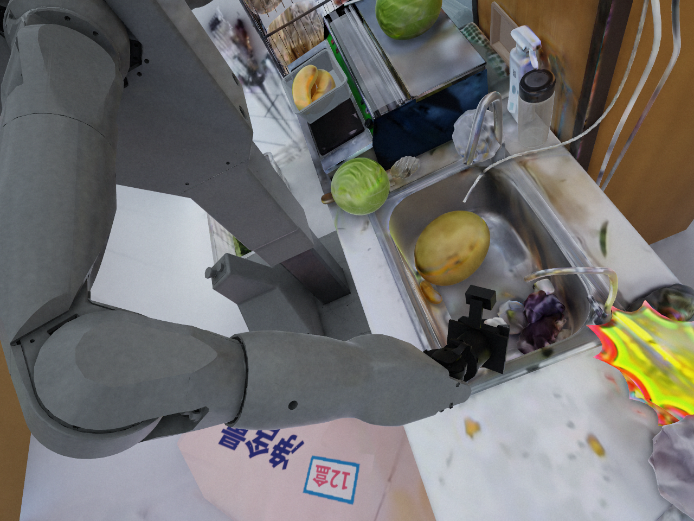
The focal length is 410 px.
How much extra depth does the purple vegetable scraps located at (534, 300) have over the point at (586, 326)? About 198 mm.
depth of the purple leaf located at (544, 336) About 905 mm.
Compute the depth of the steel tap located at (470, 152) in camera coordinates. About 756 mm.
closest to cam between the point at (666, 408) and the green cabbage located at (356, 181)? The point at (666, 408).
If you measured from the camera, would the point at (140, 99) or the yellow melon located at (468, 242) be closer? The point at (140, 99).
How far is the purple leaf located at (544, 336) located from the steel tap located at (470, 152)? About 448 mm.
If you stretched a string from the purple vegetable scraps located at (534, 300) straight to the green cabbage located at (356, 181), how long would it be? About 502 mm.
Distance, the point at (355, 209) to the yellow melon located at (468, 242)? About 281 mm.
